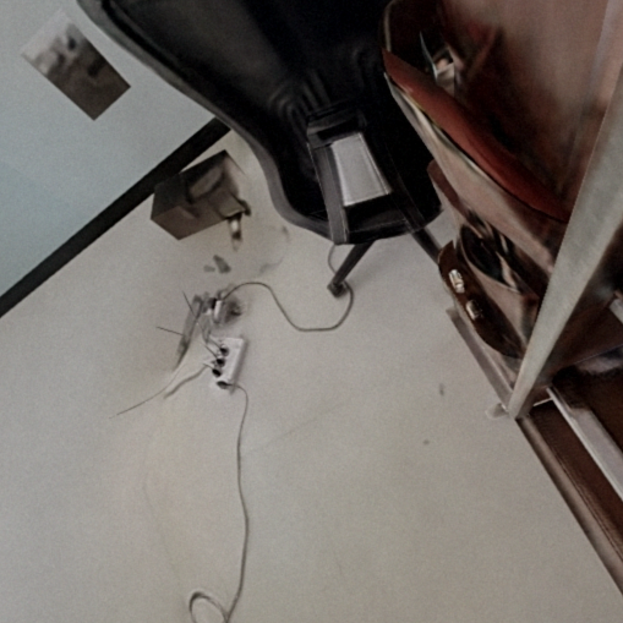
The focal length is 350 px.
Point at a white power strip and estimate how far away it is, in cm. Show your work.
Pixel: (227, 367)
Endpoints: (219, 389), (234, 339)
Span in pixels = √((234 - 219)² + (389 - 339)²) = 52 px
True span ≈ 20.3 cm
Distance = focal length × true span / span in pixels = 350 × 20.3 / 52 = 136.6 cm
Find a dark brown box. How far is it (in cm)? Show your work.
Pixel: (203, 197)
Endpoints: (153, 221), (245, 175)
Span in pixels = √((245 - 153)² + (221 - 175)²) = 103 px
True span ≈ 51.3 cm
Distance = focal length × true span / span in pixels = 350 × 51.3 / 103 = 174.3 cm
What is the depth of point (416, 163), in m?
0.762
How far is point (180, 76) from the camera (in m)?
0.578
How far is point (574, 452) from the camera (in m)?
0.684
